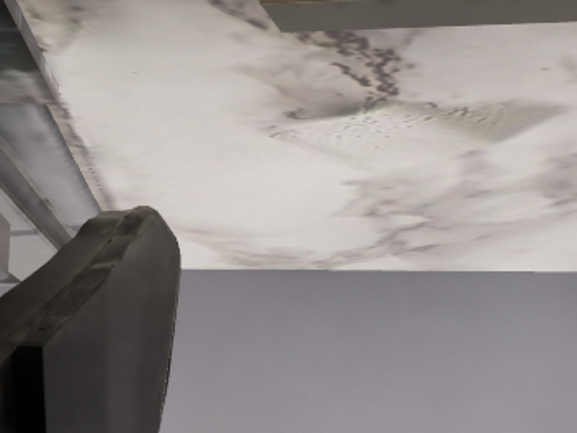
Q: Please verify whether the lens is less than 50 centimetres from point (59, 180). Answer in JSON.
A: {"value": true}
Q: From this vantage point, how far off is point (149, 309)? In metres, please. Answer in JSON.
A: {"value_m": 0.145}
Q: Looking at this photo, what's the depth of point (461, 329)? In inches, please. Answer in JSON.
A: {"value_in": 19.2}
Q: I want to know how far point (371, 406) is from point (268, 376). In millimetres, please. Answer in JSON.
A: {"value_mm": 39}
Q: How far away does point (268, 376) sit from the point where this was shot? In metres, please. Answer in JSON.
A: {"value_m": 0.483}
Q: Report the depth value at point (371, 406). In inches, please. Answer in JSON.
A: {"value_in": 19.0}
